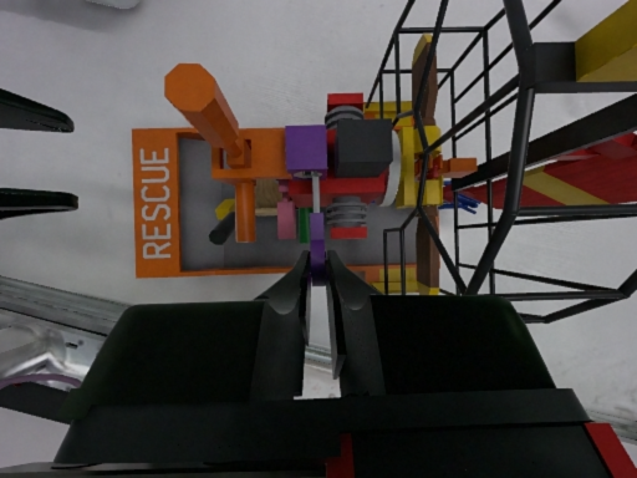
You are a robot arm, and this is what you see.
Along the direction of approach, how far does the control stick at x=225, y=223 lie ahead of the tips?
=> 6.5cm
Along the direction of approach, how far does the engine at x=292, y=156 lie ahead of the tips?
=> 3.9cm
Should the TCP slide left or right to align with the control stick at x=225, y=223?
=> left
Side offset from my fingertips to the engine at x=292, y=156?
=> left by 1.3cm
